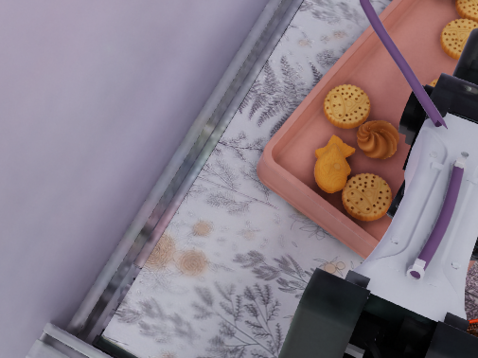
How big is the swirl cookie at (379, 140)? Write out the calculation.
Actual size ≈ 4.4 cm
Endpoints: (356, 140), (399, 140)
Size in pixels = 399 - 356 = 43 px
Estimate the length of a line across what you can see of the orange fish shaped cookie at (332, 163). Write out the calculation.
Actual size ≈ 3.4 cm
Endpoints: (317, 160), (350, 167)
Size in pixels = √((350 - 317)² + (167 - 160)²) = 34 px
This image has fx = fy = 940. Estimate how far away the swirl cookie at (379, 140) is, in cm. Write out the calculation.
Depth = focal length · actual size / size in pixels = 940 · 4.4 / 43 = 96.2 cm
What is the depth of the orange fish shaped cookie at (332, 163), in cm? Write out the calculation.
Depth = focal length · actual size / size in pixels = 940 · 3.4 / 34 = 94.0 cm
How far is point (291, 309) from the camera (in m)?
0.920
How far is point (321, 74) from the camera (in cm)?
103.8
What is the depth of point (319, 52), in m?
1.051
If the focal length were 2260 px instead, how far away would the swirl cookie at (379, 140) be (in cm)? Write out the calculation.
Depth = focal length · actual size / size in pixels = 2260 · 4.4 / 43 = 231.3 cm
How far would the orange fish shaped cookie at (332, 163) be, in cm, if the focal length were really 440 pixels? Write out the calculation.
Depth = focal length · actual size / size in pixels = 440 · 3.4 / 34 = 44.0 cm
